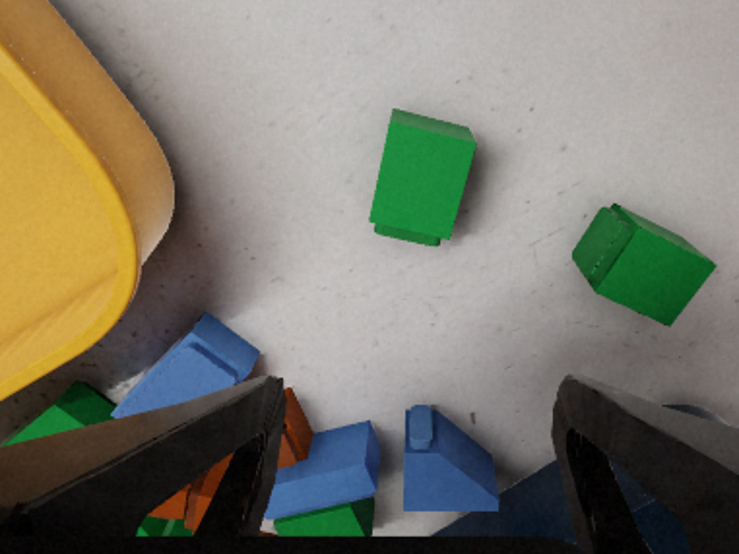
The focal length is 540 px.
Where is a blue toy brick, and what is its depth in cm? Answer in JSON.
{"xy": [445, 460], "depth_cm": 25.6}
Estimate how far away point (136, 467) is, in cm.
6.2
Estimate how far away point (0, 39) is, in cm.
14.4
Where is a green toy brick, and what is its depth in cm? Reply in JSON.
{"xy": [627, 274], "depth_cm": 21.8}
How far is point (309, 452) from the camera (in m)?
0.27
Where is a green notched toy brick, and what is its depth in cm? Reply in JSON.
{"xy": [402, 212], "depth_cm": 20.3}
